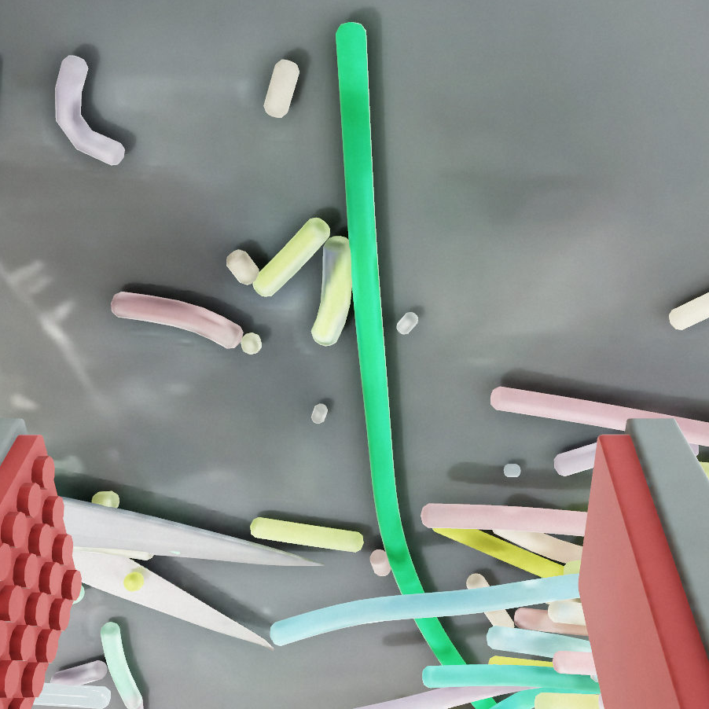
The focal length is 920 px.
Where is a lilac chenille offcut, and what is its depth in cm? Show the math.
Pixel: (79, 137)
Endpoints: (60, 68), (102, 161)
Size in the image = √((102 - 60)² + (161 - 68)²) = 102 px
Real size ≈ 2.3 cm
Distance from the camera = focal length × real size / size in the image = 920 × 2.3 / 102 = 20.7 cm
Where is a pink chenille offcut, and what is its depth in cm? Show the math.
Pixel: (209, 319)
Endpoints: (113, 298), (242, 335)
Size in the image = √((242 - 113)² + (335 - 298)²) = 134 px
Real size ≈ 3.5 cm
Distance from the camera = focal length × real size / size in the image = 920 × 3.5 / 134 = 24.0 cm
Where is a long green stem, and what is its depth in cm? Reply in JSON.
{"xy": [391, 523], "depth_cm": 27.8}
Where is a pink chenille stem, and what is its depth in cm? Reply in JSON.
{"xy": [522, 519], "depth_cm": 26.6}
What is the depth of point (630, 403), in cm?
26.3
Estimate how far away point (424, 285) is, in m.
0.24
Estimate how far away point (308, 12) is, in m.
0.21
